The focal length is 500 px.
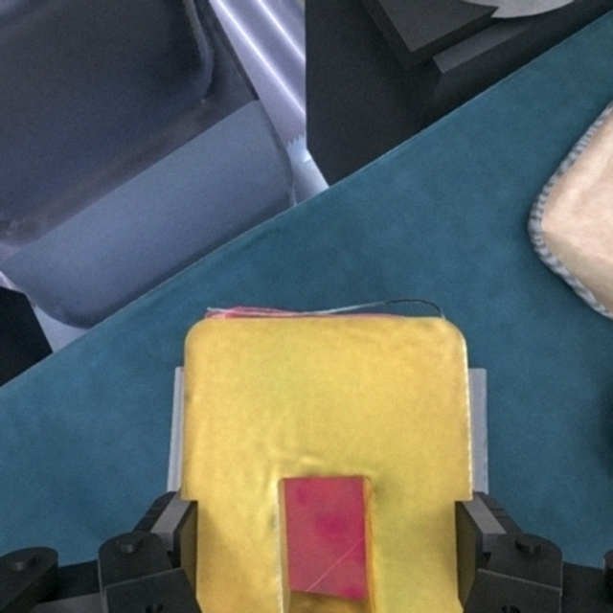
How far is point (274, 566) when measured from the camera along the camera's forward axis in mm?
121

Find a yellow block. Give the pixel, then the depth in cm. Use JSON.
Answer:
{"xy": [301, 373], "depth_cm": 12.6}

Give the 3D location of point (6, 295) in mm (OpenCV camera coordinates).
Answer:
(-311, -11, 521)

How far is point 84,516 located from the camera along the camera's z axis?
0.21 m

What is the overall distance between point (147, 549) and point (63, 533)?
0.14 metres

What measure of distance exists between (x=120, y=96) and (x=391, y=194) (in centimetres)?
20.5

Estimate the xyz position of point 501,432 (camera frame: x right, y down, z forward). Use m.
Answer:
(0.084, 0.054, 0.217)

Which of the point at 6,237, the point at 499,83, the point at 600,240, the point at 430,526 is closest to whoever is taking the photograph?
the point at 430,526

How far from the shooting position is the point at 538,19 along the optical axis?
24.8 centimetres

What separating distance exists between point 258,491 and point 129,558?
3.5 centimetres

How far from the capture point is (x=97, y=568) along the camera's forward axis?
0.10m

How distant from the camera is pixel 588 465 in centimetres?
21.5

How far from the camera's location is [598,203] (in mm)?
210

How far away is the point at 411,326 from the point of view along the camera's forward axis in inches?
4.99

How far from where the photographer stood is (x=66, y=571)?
100mm

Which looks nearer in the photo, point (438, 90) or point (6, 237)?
point (438, 90)

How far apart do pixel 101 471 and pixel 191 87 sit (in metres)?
0.27

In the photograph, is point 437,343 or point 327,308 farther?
point 327,308
